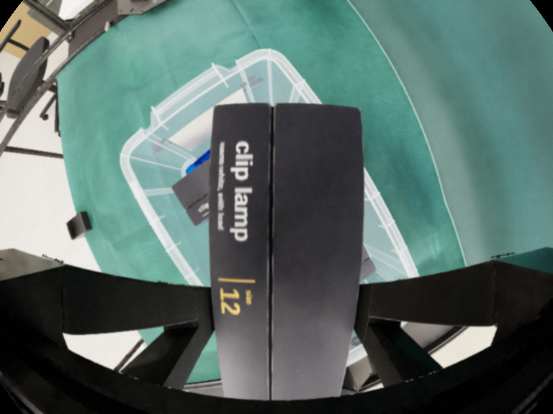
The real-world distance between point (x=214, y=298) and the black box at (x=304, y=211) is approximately 4.3 cm.
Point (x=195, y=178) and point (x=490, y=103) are 42.2 cm apart.
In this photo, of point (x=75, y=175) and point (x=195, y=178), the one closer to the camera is point (x=195, y=178).
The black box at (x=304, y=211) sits 7.1 cm from the camera.
